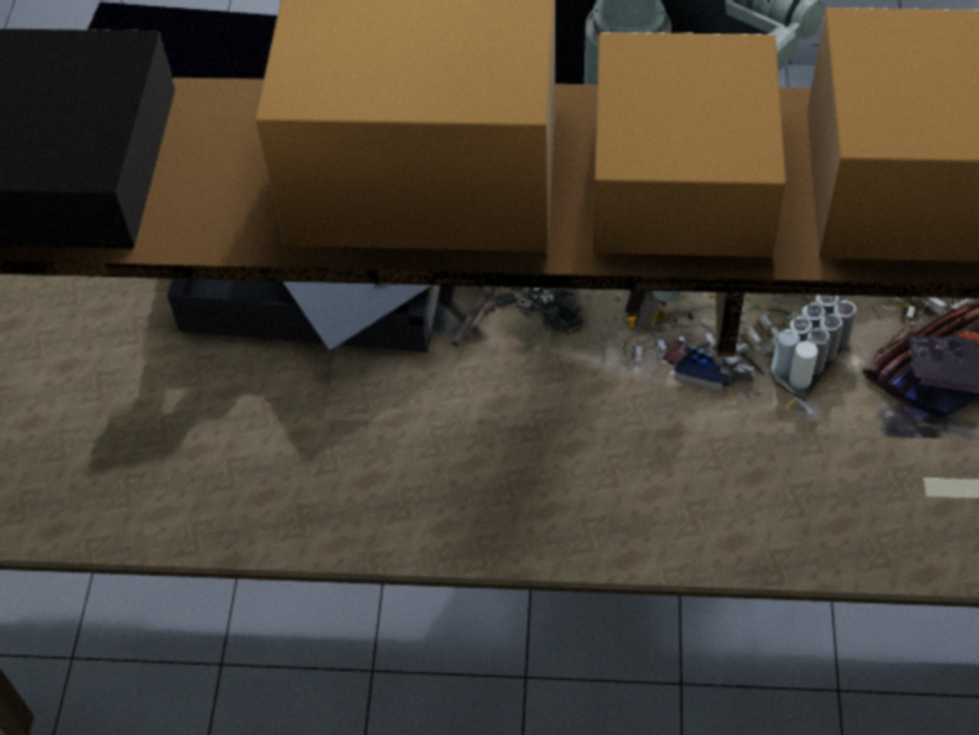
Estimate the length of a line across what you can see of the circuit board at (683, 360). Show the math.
Physical size ≈ 9.4 cm
Edge pixels: (664, 356), (720, 370)
Apparent size = sqrt((720 - 664)^2 + (370 - 356)^2) = 58 px
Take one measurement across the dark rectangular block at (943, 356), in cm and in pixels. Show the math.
Physical size ≈ 8.5 cm
Edge pixels: (942, 387), (945, 336)
Apparent size = sqrt((945 - 942)^2 + (387 - 336)^2) = 51 px
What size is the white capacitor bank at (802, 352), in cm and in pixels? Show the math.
Physical size ≈ 17.3 cm
Edge pixels: (778, 385), (842, 300)
Apparent size = sqrt((842 - 778)^2 + (385 - 300)^2) = 106 px
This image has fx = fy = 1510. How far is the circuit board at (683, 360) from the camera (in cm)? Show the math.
Depth = focal length * physical size / apparent size = 1510 * 9.4 / 58 = 244.7 cm
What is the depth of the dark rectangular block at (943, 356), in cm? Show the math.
Depth = focal length * physical size / apparent size = 1510 * 8.5 / 51 = 251.7 cm
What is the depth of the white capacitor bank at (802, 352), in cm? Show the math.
Depth = focal length * physical size / apparent size = 1510 * 17.3 / 106 = 246.4 cm
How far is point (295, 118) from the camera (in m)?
1.551
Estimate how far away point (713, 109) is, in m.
1.648
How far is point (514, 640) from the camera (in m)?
3.074
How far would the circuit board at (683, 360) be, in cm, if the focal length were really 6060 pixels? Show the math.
Depth = focal length * physical size / apparent size = 6060 * 9.4 / 58 = 982.1 cm
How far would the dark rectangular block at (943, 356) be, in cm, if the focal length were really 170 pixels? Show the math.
Depth = focal length * physical size / apparent size = 170 * 8.5 / 51 = 28.3 cm
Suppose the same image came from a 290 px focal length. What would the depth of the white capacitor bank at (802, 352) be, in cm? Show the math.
Depth = focal length * physical size / apparent size = 290 * 17.3 / 106 = 47.3 cm
